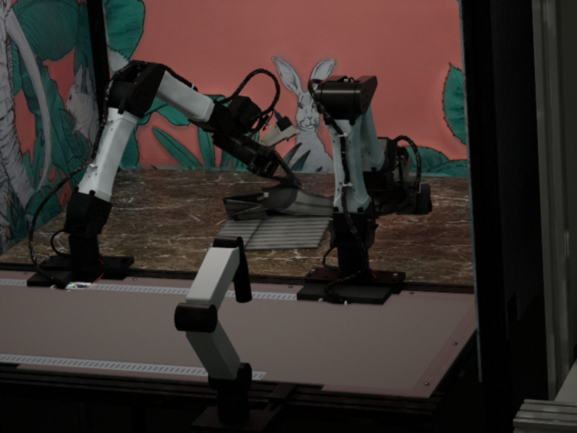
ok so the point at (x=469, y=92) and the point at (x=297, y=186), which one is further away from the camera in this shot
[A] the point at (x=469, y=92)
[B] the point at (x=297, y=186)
[B] the point at (x=297, y=186)

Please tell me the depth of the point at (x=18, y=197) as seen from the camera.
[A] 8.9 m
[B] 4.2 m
[B] 4.2 m

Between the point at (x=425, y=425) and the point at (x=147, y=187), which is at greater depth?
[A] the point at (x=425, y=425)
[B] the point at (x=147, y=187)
[B] the point at (x=147, y=187)

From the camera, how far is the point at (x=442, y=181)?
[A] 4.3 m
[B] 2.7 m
[A] 4.3 m

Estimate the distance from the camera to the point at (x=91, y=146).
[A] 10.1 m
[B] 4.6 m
[B] 4.6 m

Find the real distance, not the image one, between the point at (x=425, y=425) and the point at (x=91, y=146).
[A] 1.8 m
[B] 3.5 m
[A] 1.8 m

